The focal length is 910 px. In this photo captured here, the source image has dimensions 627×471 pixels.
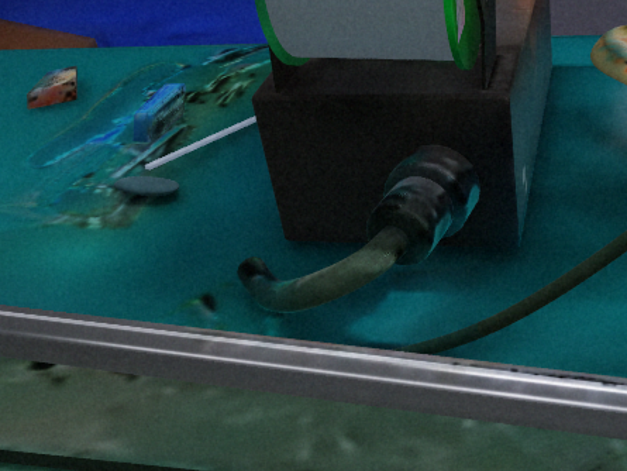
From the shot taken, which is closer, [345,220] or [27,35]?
[345,220]

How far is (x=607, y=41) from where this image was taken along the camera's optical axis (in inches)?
16.67

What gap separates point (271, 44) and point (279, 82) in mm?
29

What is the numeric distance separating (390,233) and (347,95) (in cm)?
6.4

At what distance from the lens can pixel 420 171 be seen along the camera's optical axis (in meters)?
0.32

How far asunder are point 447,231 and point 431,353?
4.9cm

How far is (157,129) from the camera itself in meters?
0.49

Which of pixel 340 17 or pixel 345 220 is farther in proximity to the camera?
pixel 345 220

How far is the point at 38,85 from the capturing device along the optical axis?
55.9 cm

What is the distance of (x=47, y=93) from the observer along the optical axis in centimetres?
55.1

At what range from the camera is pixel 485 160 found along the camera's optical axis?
33.9 cm

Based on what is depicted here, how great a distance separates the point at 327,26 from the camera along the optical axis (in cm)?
31.3

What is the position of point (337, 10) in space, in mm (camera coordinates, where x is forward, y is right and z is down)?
(307, 8, -76)

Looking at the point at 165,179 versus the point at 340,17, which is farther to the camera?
the point at 165,179

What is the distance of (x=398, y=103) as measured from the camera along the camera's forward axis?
0.34 meters

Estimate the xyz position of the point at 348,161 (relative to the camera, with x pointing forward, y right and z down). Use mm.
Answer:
(356, 14, -29)

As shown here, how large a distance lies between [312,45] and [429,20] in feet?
0.15

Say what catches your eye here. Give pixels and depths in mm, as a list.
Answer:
- small blue block [147,127]: 487 mm
